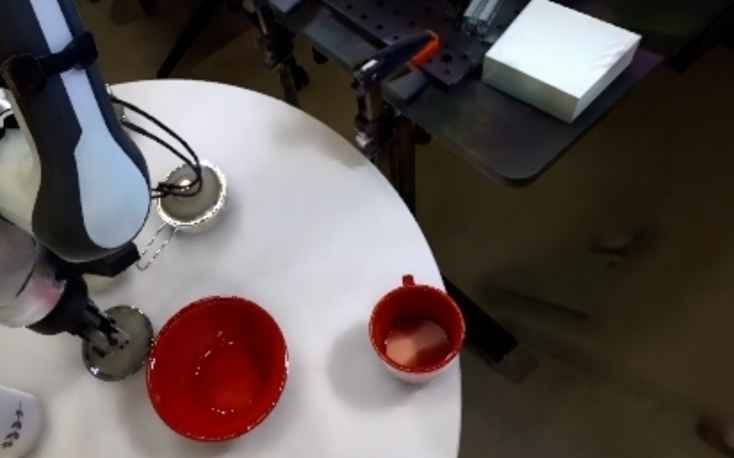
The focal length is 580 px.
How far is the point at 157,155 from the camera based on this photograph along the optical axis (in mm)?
801

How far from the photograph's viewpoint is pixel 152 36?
1.935 meters

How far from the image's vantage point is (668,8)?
0.678 meters

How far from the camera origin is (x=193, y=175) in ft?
2.405

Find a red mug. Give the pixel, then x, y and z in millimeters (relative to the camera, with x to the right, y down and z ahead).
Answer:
(432, 328), at (68, 113, 653)

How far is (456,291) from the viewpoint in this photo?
1378 millimetres

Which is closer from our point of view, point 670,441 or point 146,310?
point 146,310

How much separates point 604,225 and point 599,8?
0.895m

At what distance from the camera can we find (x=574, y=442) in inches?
50.22

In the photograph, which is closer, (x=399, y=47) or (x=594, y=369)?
(x=399, y=47)

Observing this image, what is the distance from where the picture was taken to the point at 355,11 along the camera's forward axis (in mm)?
707

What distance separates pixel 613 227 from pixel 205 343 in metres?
1.136

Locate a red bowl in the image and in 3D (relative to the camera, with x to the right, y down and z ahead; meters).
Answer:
(200, 353), at (-0.201, 0.150, 0.656)

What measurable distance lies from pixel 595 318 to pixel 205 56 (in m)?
1.372

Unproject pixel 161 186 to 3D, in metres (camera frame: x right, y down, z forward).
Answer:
(-0.258, -0.053, 0.693)

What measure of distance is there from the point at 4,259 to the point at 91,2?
195.7 centimetres

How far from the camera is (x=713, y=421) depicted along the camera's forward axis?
4.201 ft

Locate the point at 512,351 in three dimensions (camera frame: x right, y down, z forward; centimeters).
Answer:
(32.2, 28.8, 137.2)

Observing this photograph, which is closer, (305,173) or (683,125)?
(305,173)

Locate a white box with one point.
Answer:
[590, 56]
